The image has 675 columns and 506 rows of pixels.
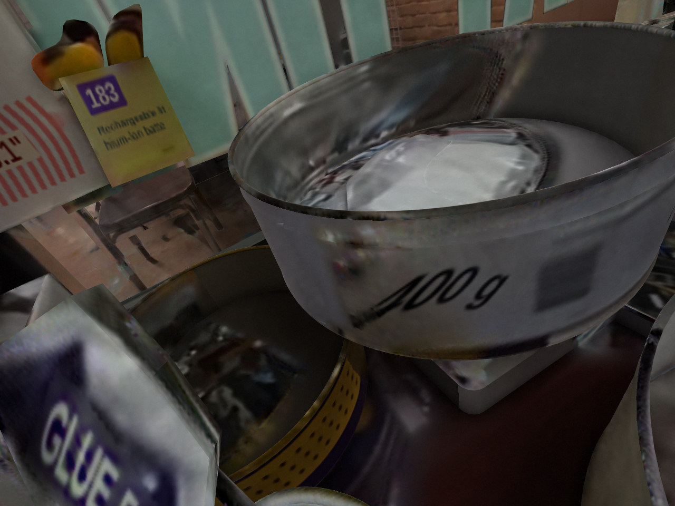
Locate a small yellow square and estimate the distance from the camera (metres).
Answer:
(106, 99), 0.190 metres

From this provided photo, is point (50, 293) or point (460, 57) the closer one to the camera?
point (50, 293)

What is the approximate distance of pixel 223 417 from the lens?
0.694ft

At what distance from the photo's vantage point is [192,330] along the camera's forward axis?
0.271 meters

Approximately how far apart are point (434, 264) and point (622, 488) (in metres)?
0.081

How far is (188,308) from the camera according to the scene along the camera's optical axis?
0.268 meters

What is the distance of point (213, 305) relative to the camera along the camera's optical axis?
28.0 centimetres

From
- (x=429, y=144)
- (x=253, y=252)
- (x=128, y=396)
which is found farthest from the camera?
(x=253, y=252)

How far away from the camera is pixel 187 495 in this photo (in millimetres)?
77

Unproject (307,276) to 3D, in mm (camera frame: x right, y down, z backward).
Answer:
(-12, 10, -143)

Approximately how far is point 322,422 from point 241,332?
111 millimetres

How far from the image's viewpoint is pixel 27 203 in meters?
0.217

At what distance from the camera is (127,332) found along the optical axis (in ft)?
0.245

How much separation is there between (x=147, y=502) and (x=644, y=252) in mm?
160

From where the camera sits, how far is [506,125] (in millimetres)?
230

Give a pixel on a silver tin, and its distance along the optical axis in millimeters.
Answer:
[598, 256], 108 millimeters

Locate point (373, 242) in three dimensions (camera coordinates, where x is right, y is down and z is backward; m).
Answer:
(0.011, -0.003, -0.107)

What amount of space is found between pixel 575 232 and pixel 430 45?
0.192 meters

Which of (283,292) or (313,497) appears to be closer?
(313,497)
